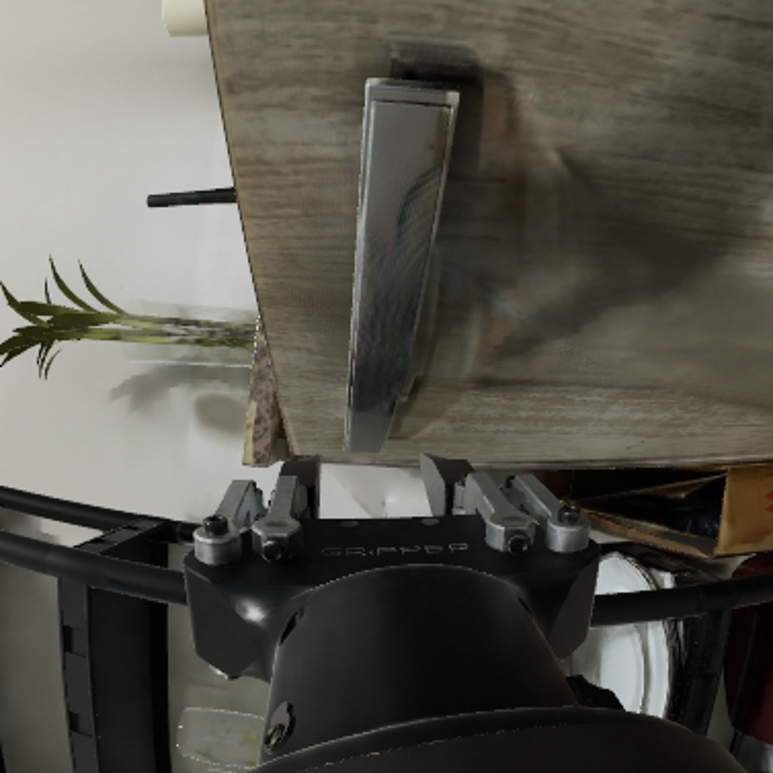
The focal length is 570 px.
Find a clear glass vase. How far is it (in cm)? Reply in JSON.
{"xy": [236, 335], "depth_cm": 63.7}
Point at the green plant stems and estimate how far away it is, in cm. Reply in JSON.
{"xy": [25, 339], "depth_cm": 64.2}
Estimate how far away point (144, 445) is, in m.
0.76
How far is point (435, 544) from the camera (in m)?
0.12
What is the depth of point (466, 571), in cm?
8.7
